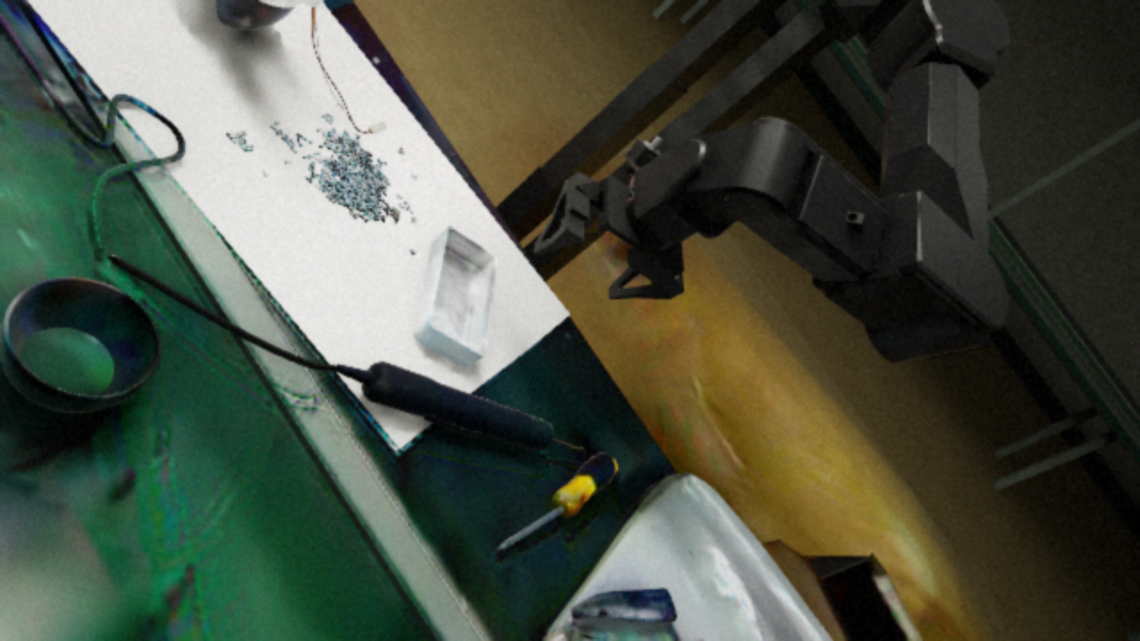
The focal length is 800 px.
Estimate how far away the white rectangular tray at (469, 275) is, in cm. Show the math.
Real size ≈ 7.2 cm
Edge pixels: (422, 290), (491, 303)
Size in the image = √((491 − 422)² + (303 − 290)²) = 70 px
Distance = focal length × real size ÷ size in the image = 800 × 7.2 ÷ 70 = 82.3 cm
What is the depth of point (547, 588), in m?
0.69
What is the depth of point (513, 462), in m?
0.74
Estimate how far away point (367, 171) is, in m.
0.82
